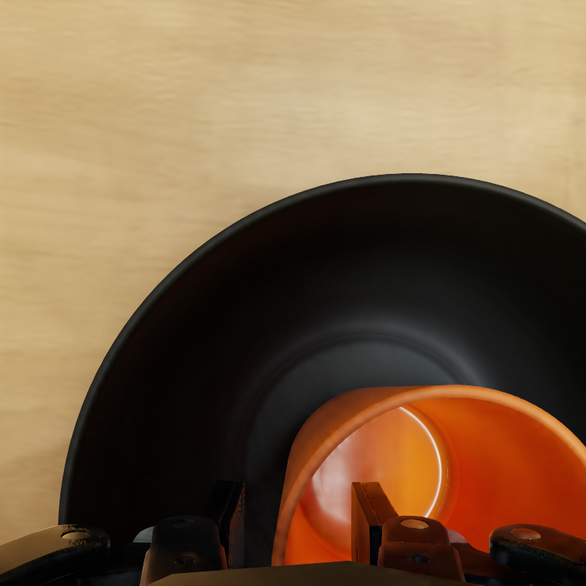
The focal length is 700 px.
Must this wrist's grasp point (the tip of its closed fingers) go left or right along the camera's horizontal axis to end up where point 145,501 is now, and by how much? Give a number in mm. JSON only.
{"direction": "left", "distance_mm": 44}

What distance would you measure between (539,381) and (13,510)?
0.575 feet

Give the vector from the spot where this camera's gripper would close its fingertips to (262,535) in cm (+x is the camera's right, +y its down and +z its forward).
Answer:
(-1.1, 2.2, 5.5)

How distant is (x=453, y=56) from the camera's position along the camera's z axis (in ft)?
0.791

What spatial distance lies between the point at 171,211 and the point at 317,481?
100 millimetres

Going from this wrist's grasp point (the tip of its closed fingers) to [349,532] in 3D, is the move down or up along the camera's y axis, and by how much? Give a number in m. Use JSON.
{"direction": "down", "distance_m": 0.021}

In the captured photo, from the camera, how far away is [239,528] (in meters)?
0.157

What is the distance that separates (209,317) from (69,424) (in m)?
0.064

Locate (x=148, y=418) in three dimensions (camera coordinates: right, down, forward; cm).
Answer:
(-4.2, 3.6, 20.2)

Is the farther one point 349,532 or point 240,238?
point 349,532

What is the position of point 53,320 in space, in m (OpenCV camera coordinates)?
(-0.078, 0.009, 0.227)

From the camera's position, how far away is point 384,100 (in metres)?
0.238

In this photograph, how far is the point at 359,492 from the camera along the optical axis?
0.161m

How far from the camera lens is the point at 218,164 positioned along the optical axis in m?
0.233

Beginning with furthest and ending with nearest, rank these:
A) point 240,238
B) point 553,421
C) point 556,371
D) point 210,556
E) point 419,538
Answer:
point 556,371 → point 240,238 → point 553,421 → point 419,538 → point 210,556

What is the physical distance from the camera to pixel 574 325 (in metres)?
0.210

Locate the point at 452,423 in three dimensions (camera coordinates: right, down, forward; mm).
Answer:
(48, 39, 211)

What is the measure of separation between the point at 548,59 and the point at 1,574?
0.753 ft

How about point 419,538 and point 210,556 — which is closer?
point 210,556

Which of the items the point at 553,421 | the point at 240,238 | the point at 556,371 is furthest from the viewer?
the point at 556,371

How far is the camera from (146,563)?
9.8cm

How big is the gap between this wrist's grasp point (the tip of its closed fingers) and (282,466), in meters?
0.057

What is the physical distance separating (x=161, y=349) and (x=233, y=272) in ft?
0.097

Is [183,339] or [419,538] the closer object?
[419,538]

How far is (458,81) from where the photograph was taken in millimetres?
241

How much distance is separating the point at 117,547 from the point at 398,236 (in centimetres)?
11.8

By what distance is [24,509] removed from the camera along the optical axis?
0.225 m
